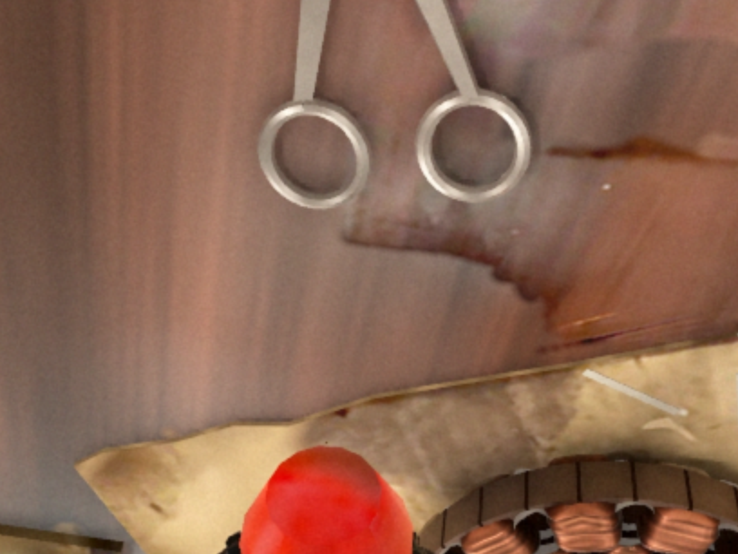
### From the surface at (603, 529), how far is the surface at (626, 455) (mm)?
27 mm

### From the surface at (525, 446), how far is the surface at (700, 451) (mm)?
49 mm

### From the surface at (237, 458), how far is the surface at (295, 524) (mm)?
268 mm

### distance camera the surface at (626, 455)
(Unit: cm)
31.8 cm

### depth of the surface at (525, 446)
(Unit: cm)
31.8 cm

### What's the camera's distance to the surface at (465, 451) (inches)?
12.6 in

